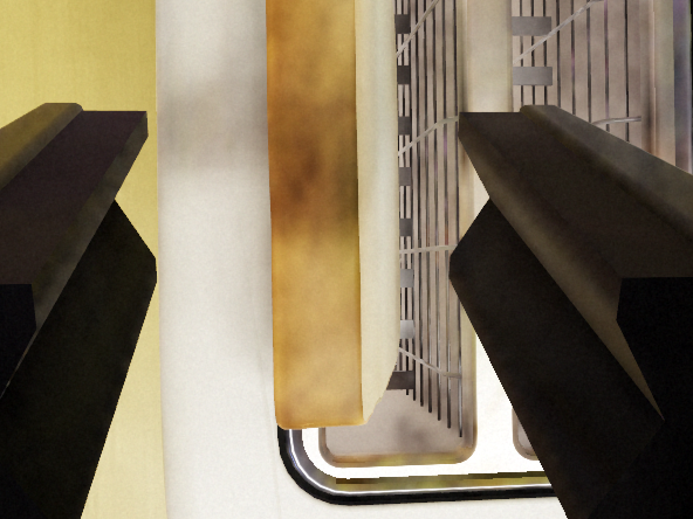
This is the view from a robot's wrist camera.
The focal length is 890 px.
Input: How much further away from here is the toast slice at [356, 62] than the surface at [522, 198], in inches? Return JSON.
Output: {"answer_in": 2.4}
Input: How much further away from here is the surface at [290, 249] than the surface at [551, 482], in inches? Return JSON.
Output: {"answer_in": 2.8}
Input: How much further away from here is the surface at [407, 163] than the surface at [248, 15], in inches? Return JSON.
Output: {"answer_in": 3.6}
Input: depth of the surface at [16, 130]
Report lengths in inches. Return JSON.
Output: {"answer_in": 3.5}
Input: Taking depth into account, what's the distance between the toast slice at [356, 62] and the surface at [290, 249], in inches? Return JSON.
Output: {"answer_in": 1.2}
